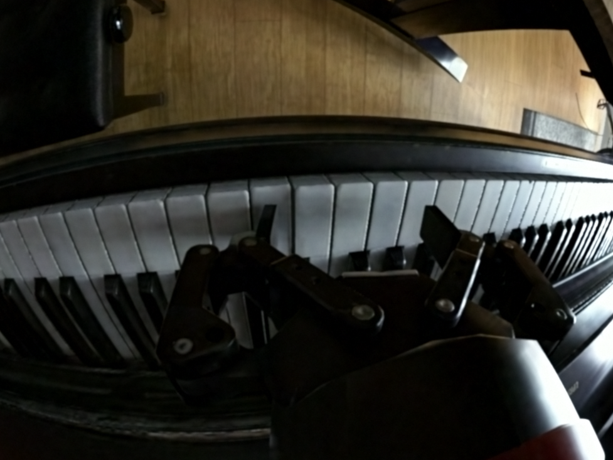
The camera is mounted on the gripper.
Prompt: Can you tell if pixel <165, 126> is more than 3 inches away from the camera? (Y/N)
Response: Y

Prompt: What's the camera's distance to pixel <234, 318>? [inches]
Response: The depth is 7.5 inches.

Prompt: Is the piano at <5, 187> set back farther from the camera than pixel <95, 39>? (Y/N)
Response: N

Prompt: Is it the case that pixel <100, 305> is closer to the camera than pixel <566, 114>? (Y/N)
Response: Y

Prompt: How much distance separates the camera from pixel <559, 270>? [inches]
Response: About 11.0 inches from the camera.

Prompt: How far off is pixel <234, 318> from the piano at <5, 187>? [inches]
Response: roughly 8.0 inches

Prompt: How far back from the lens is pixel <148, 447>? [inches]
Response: 5.5 inches, roughly.

